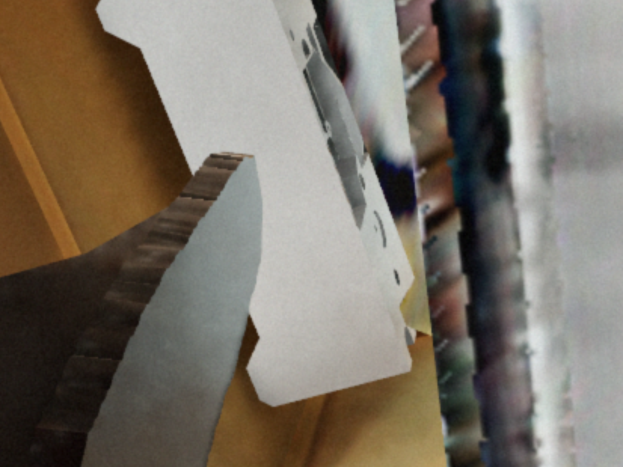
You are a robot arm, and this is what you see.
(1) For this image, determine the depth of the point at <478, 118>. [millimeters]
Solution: 125
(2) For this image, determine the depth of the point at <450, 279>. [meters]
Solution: 0.13
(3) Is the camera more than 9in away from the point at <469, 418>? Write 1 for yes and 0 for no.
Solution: 0
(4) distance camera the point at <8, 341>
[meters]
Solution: 0.10
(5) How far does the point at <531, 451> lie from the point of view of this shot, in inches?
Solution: 6
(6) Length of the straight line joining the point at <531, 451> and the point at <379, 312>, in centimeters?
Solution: 24
